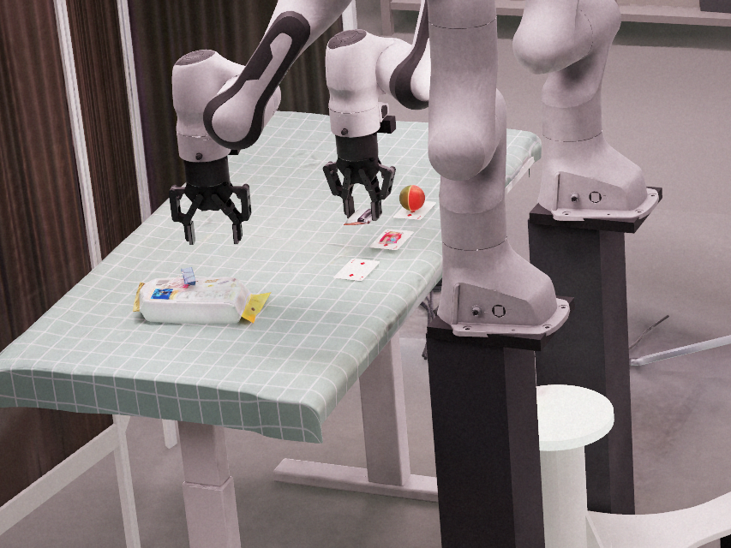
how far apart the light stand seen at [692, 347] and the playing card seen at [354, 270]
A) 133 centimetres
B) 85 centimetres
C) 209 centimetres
A
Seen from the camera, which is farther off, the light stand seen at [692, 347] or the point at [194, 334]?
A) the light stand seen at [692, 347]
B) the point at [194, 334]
A
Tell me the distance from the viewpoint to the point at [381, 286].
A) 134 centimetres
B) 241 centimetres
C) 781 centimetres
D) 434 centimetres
D
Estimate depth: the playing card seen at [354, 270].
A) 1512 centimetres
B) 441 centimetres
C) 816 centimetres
B
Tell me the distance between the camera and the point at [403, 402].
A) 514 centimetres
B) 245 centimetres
A
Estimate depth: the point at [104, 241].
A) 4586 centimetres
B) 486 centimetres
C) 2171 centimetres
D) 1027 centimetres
B
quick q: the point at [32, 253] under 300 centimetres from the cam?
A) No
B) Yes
A
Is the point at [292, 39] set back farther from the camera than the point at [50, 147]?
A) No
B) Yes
A
